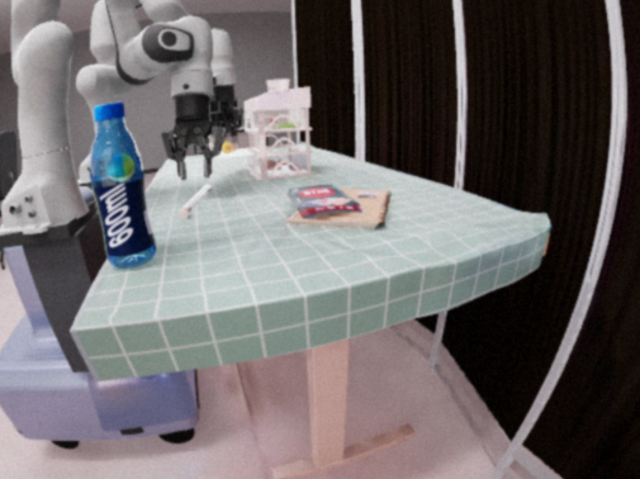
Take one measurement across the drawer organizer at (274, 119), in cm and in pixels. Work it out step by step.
Actual size ≈ 22.3 cm
Edge pixels: (259, 95), (263, 179)
Size in the image = √((263 − 259)² + (179 − 95)²) = 84 px
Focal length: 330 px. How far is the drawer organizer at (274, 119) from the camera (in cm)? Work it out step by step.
Depth = focal length × actual size / size in the image = 330 × 22.3 / 84 = 87.6 cm
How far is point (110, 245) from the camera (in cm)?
36.8
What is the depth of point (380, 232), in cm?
48.6
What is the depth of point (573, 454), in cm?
42.8
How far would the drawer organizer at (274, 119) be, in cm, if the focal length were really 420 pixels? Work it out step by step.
Depth = focal length × actual size / size in the image = 420 × 22.3 / 84 = 111.5 cm
